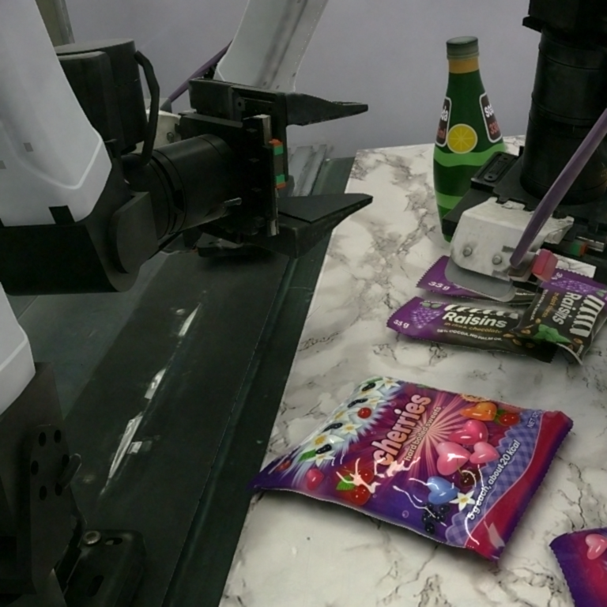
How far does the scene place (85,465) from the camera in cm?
65.4

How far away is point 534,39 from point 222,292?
55.7cm

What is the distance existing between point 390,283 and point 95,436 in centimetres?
30.2

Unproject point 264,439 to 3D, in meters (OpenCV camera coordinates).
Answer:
(-0.028, 0.097, 0.684)

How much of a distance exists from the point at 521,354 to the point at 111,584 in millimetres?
343

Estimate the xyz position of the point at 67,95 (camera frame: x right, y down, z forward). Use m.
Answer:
(-0.119, -0.105, 0.486)

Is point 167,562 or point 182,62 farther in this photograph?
point 182,62

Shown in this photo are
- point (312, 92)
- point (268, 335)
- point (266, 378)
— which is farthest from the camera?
point (312, 92)

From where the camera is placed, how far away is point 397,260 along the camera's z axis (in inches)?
35.26

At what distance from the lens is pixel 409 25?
1.189 meters

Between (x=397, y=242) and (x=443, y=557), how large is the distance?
451 mm

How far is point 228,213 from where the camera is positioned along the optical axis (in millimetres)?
649

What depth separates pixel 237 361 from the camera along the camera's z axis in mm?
756

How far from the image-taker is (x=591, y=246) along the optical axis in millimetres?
605

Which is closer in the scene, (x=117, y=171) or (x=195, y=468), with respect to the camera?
(x=117, y=171)

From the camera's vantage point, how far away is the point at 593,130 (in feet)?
1.628

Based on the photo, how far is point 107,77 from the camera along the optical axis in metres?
0.548

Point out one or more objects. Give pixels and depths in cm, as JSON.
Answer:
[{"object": "purple candy bag", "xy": [422, 454], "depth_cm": 56.8}]
